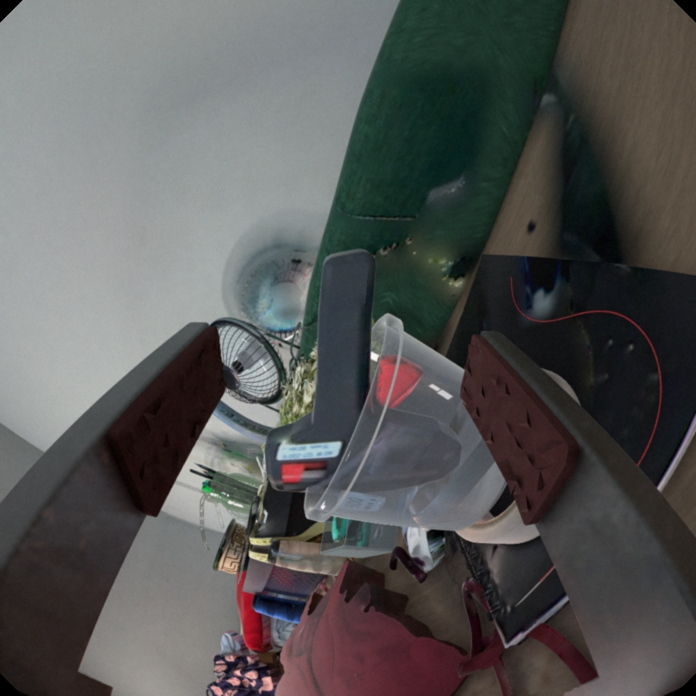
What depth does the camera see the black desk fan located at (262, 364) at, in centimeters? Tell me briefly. I'd estimate 40.9 centimetres.
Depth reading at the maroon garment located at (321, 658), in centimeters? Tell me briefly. Estimated at 21.9 centimetres.
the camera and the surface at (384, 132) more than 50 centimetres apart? nope
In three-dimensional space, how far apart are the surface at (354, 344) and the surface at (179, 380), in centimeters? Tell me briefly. Around 9.9 centimetres.
